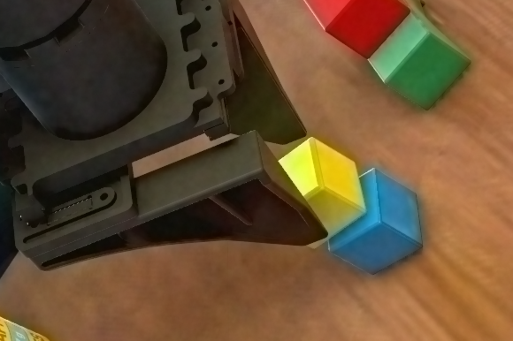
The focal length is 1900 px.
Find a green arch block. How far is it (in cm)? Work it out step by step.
Pixel: (408, 70)
Endpoints: (369, 61), (426, 17)
Size in pixels = sqrt((426 - 369)^2 + (61 - 17)^2) = 72 px
True size: about 3.1 cm
Depth = focal length * true size / size in pixels = 1900 * 3.1 / 72 = 81.8 cm
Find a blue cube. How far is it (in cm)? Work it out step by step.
Pixel: (382, 234)
Endpoints: (359, 268), (405, 186)
Size in pixels = sqrt((405 - 359)^2 + (268 - 186)^2) = 94 px
True size: about 4.0 cm
Depth = focal length * true size / size in pixels = 1900 * 4.0 / 94 = 80.9 cm
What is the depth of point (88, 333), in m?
0.961
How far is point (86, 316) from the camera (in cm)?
96.6
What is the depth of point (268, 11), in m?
0.947
